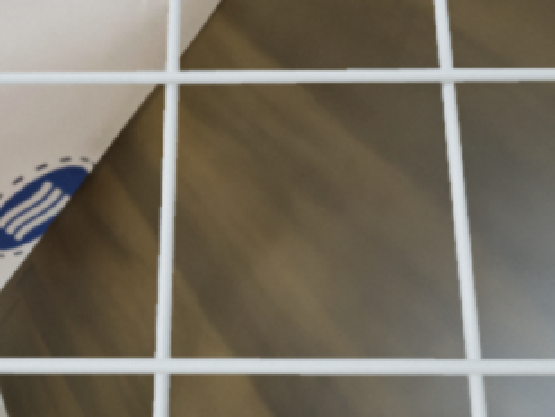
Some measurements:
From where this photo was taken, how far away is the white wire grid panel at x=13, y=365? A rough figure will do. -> about 9 cm
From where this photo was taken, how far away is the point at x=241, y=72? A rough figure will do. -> about 11 cm
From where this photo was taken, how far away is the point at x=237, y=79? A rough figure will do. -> about 11 cm
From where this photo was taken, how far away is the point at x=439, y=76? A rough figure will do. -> about 11 cm
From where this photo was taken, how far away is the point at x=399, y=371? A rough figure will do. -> about 9 cm
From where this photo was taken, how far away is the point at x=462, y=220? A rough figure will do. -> about 10 cm
